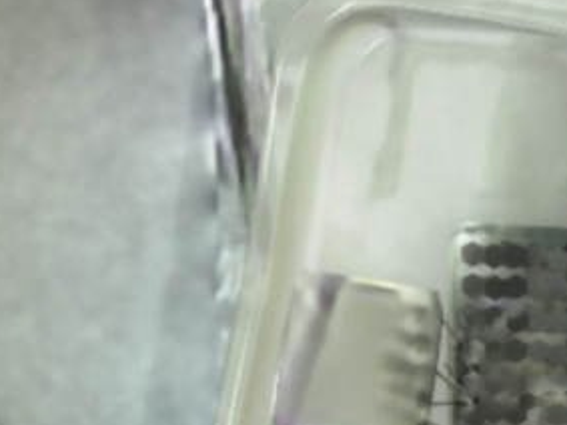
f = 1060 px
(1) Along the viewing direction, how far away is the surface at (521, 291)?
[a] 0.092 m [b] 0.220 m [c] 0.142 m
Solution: b
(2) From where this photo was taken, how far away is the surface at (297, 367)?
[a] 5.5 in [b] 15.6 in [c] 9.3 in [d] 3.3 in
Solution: c
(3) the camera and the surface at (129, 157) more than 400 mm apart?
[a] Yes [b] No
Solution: b
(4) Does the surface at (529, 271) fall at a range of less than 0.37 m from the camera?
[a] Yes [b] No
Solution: a
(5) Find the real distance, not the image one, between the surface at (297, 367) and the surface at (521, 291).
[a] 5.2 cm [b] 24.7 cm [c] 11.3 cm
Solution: a
